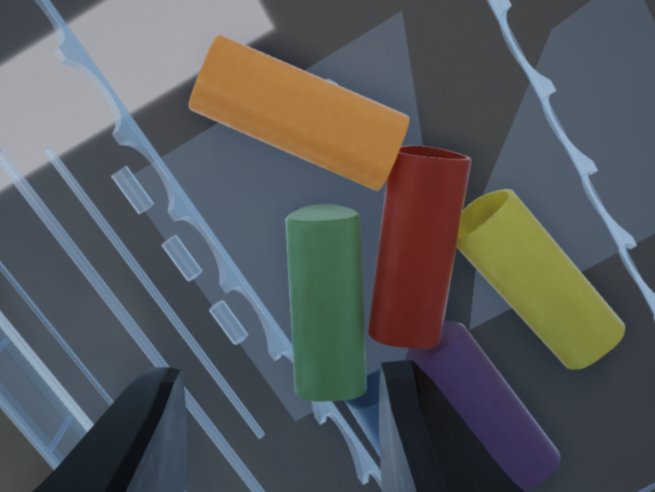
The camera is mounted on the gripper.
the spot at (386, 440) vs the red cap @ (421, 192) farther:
red cap @ (421, 192)
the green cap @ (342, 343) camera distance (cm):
12
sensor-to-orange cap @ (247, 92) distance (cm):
10
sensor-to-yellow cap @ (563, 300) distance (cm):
12
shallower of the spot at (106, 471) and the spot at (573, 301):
spot at (106, 471)
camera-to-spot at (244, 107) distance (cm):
10
